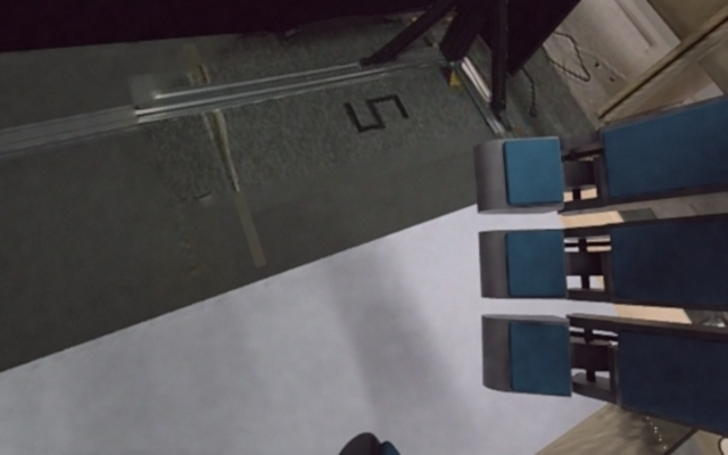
Relative to the camera, point (333, 206) sits at a depth of 1.004 m.
In this photo, of point (389, 266) and point (72, 32), the more distant one is point (72, 32).
The distance between the camera and point (463, 437) comes out to 0.221 m.
The camera sees point (348, 107) at a depth of 1.148 m.
In the real scene, point (348, 107) and point (463, 437) are separated by 1.071 m, point to point.
The extra depth of point (337, 159) over point (636, 280) is 0.959 m.
Between point (337, 159) and point (72, 32), the distance is 0.778 m.
The segment joining point (389, 266) and point (636, 280) has a length of 0.160 m.
